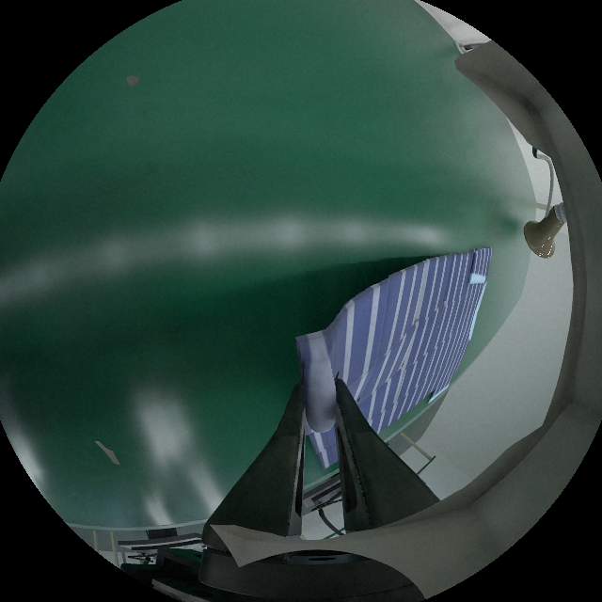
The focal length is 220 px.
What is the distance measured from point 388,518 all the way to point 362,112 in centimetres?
20.7

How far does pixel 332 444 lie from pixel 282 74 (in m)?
0.366

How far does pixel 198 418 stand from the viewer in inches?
5.58

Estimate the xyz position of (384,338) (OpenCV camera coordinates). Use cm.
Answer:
(6.5, 2.9, 16.3)

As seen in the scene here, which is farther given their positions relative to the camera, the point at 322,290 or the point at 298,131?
the point at 322,290

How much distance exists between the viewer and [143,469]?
0.130 m

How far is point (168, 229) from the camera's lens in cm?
9.5

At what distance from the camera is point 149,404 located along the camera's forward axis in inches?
4.65

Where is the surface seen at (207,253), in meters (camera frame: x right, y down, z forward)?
(-0.050, -0.025, 0.110)

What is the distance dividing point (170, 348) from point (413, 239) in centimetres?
21.6

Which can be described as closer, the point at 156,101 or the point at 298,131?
the point at 156,101

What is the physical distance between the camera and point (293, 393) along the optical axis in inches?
3.48

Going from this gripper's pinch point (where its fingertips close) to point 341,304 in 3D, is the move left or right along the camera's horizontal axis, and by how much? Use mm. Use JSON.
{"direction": "right", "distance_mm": 23}

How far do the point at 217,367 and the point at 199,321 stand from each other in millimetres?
36

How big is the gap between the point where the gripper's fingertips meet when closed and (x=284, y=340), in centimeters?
6.0

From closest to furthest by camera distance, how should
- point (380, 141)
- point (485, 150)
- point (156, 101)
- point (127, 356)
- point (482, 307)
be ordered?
point (156, 101) → point (127, 356) → point (380, 141) → point (485, 150) → point (482, 307)

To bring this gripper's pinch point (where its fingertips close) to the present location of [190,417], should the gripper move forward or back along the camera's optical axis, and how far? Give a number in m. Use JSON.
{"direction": "forward", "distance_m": 0.038}

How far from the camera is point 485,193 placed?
0.845ft

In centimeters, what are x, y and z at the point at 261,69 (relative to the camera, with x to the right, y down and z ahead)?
(-2.3, -13.6, 7.8)

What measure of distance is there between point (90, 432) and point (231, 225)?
0.193m

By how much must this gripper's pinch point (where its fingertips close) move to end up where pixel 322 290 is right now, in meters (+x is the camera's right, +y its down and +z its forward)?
(0.006, -0.049, 0.055)

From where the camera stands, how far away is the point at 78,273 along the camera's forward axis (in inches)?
2.94

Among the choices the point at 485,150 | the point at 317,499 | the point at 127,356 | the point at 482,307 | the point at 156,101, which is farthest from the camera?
the point at 482,307

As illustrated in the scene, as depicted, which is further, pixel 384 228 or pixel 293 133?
pixel 384 228

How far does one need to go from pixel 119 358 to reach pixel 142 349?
18 millimetres

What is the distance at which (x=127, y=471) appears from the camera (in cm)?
12.1

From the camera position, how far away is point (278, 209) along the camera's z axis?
12.0 centimetres
